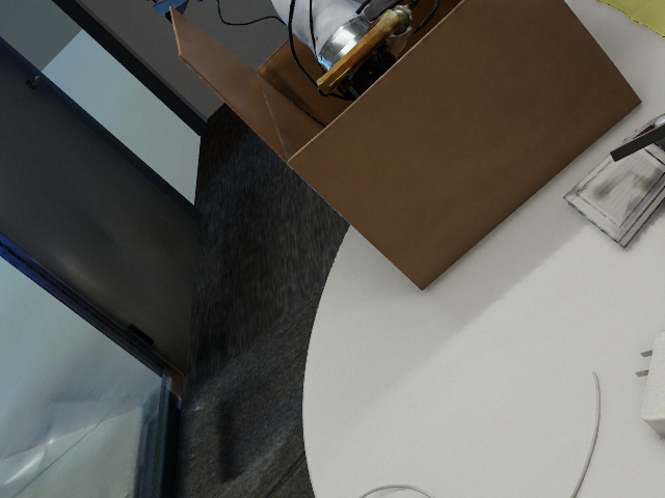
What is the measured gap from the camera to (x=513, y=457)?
871 millimetres

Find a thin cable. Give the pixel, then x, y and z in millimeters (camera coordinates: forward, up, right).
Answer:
(597, 387), at (847, -130, 250)

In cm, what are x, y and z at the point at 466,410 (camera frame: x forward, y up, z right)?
(96.6, -17.3, 14.3)

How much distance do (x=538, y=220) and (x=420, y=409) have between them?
0.277m

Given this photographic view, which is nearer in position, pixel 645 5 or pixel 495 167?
pixel 495 167

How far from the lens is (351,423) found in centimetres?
109.9

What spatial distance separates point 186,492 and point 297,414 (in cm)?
47.4

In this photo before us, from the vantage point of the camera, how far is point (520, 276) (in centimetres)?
105.4

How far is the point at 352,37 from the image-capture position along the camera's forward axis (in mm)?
1178

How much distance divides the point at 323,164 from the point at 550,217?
0.923ft

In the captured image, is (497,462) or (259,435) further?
(259,435)

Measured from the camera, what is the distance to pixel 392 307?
1.210m

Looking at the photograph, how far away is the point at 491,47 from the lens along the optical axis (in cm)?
104.0

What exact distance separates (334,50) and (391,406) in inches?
18.48

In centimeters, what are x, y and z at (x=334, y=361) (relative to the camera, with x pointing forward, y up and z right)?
(122.4, -15.3, 0.2)

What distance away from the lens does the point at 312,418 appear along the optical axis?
1169mm

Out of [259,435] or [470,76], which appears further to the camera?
[259,435]

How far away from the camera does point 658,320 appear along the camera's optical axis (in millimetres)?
855
